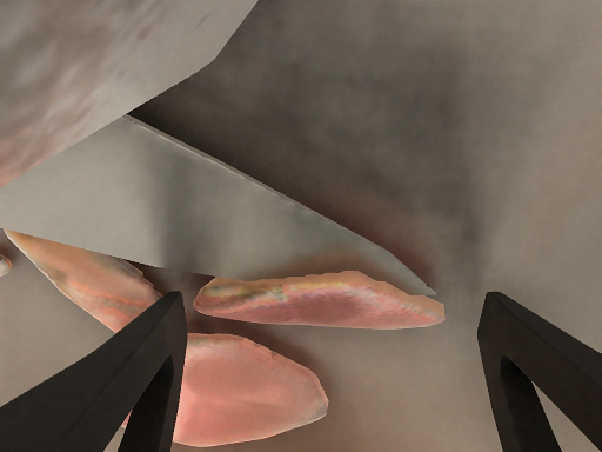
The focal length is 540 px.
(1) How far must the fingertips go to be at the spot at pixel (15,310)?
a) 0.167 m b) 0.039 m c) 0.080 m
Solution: c
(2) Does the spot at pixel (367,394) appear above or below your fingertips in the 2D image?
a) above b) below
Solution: b
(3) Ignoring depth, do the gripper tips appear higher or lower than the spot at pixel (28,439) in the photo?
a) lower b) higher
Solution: b
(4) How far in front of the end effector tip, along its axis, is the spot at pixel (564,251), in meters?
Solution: 0.005 m
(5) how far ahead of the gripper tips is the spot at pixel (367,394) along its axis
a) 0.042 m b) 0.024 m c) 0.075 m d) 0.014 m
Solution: d
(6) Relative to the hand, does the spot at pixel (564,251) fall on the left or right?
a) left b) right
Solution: b
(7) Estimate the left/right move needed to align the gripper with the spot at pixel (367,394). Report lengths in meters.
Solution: 0.013 m to the right
